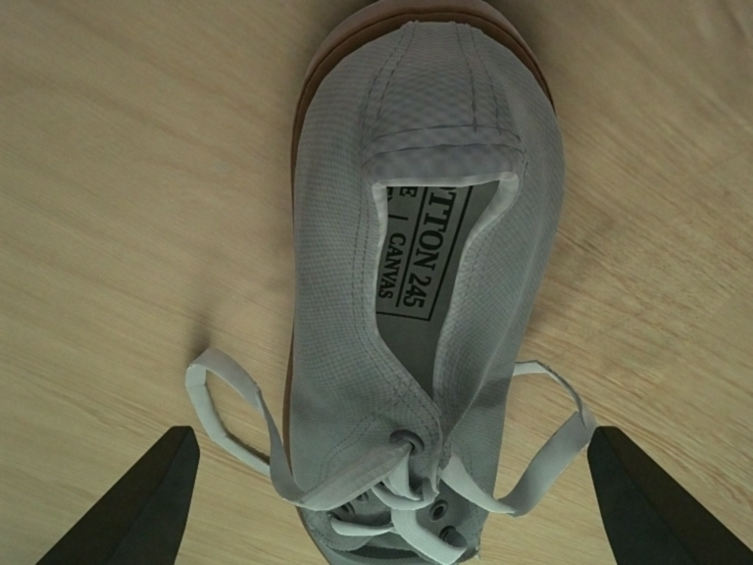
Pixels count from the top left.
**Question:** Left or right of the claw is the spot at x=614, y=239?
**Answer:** right

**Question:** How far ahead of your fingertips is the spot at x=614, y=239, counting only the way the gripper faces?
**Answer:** around 7 cm

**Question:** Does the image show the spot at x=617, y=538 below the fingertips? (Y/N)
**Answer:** Y

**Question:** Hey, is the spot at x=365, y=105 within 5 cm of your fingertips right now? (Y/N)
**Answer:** N

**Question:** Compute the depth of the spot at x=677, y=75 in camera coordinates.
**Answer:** around 13 cm

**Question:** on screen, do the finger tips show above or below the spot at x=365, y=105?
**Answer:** below

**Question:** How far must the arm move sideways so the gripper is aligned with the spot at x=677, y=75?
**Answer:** right by 8 cm

